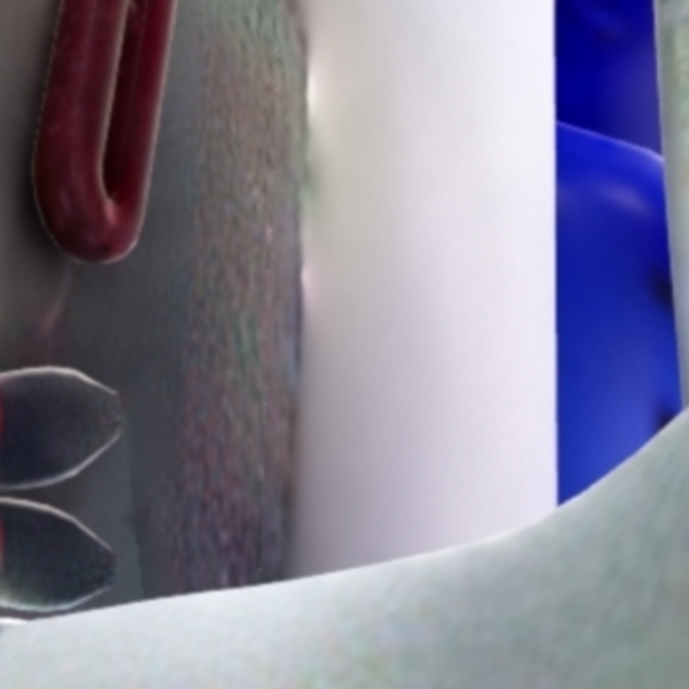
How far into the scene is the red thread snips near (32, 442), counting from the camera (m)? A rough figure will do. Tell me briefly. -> The red thread snips near (32, 442) lies at roughly 0.27 m from the camera.
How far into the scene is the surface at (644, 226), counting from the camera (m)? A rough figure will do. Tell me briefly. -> The surface at (644, 226) lies at roughly 0.77 m from the camera.
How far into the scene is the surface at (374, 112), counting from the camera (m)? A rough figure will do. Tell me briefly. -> The surface at (374, 112) lies at roughly 0.49 m from the camera.
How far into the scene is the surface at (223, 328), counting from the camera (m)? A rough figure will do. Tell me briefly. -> The surface at (223, 328) lies at roughly 0.37 m from the camera.
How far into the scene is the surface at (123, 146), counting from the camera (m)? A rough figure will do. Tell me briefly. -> The surface at (123, 146) lies at roughly 0.31 m from the camera.
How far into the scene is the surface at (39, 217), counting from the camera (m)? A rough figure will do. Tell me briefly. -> The surface at (39, 217) lies at roughly 0.30 m from the camera.
